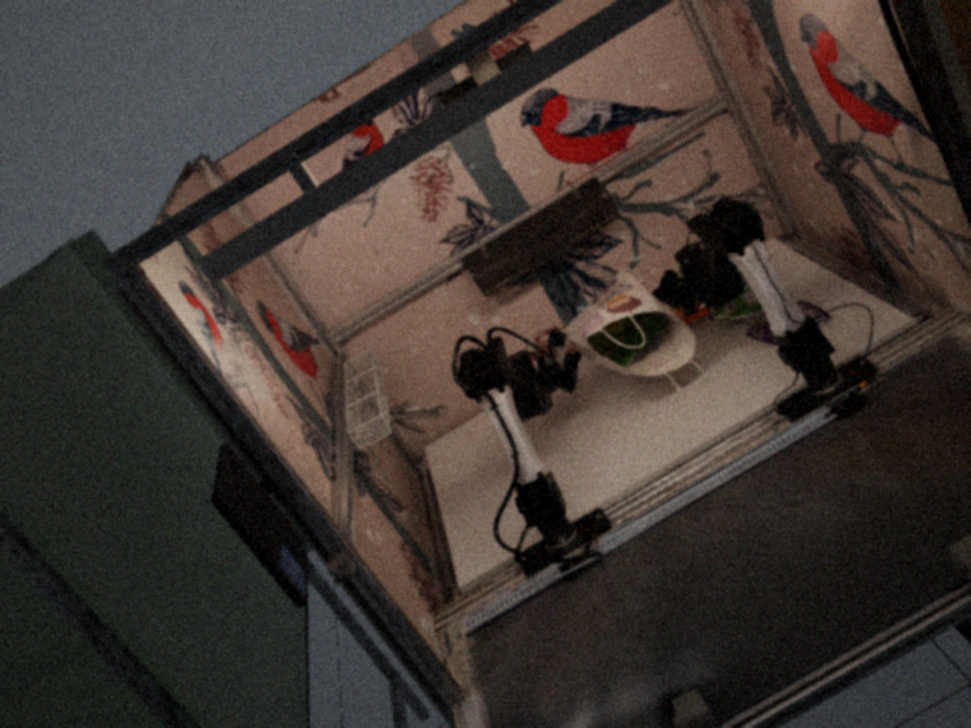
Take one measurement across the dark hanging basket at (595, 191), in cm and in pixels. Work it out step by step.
Actual size ≈ 40.6 cm
Opposite edges: (470, 274), (606, 191)
Size in the image = √((606 − 470)² + (274 − 191)²) = 159 px
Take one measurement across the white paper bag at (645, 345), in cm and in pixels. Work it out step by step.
Actual size ≈ 18.5 cm
Opposite edges: (621, 373), (674, 314)
Size in the image = √((674 − 621)² + (373 − 314)²) = 79 px
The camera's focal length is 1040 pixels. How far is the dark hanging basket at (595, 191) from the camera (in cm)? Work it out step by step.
Depth = focal length × actual size ÷ size in the image = 1040 × 40.6 ÷ 159 = 265.6 cm
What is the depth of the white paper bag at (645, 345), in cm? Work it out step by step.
Depth = focal length × actual size ÷ size in the image = 1040 × 18.5 ÷ 79 = 243.5 cm
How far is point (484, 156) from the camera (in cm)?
262.9
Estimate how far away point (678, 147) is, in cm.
268.7
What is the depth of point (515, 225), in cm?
264.8
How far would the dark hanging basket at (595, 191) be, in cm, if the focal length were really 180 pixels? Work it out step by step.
Depth = focal length × actual size ÷ size in the image = 180 × 40.6 ÷ 159 = 46.0 cm
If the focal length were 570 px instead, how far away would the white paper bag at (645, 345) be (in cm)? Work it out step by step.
Depth = focal length × actual size ÷ size in the image = 570 × 18.5 ÷ 79 = 133.5 cm
